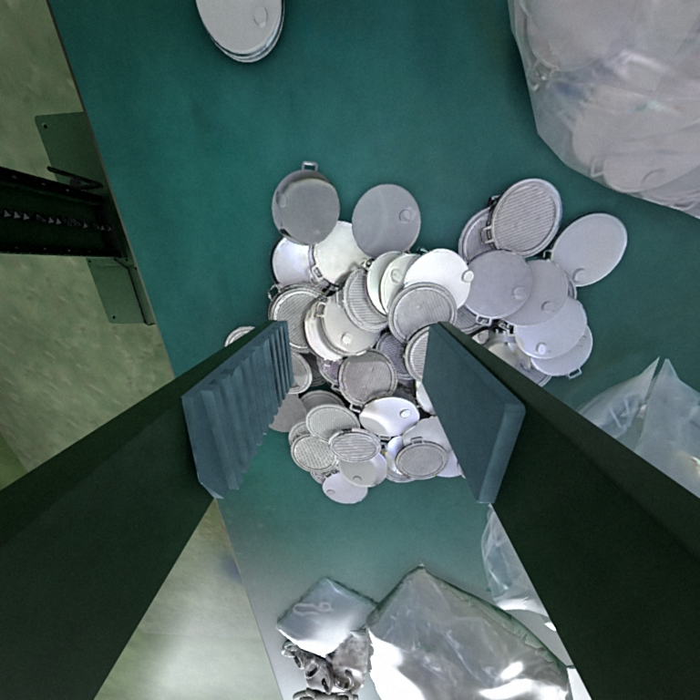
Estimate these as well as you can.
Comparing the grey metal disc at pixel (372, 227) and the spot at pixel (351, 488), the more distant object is the spot at pixel (351, 488).
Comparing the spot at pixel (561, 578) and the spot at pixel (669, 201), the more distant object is the spot at pixel (669, 201).
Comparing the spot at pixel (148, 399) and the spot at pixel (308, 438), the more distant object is the spot at pixel (308, 438).
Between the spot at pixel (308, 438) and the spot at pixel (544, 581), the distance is 18 cm.
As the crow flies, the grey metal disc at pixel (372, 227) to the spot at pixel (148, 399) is 14 cm.
